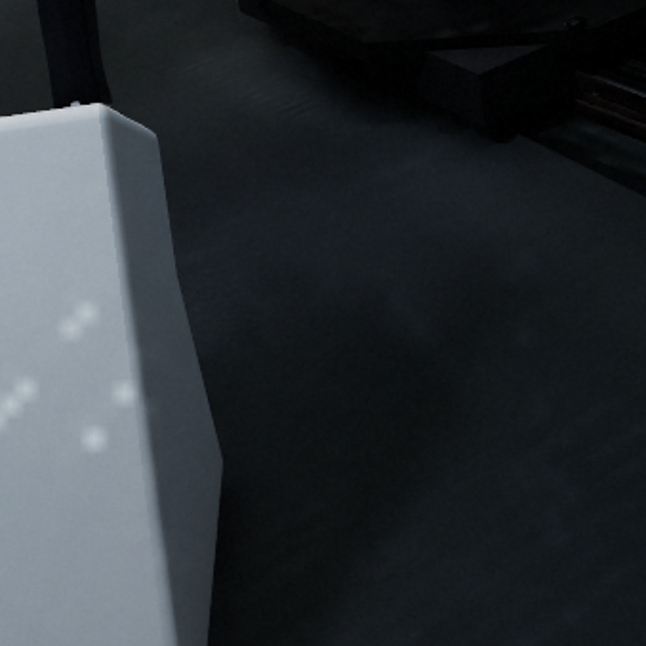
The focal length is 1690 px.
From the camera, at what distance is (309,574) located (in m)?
0.45

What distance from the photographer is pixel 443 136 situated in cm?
65.1

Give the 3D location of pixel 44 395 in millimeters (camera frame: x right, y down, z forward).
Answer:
(-64, 17, 389)

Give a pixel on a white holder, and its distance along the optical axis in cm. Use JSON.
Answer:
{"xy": [14, 412], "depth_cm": 38.9}

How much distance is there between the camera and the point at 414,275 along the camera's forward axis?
569 mm

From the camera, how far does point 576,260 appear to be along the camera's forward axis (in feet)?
1.84

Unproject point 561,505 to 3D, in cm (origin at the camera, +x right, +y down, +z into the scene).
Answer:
(6.3, 4.8, 45.8)

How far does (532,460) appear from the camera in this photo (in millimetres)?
476

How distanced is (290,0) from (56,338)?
1.112 ft

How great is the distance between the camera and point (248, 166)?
25.84 inches

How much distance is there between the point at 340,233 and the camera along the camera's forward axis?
0.60 meters

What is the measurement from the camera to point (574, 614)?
42.3 centimetres
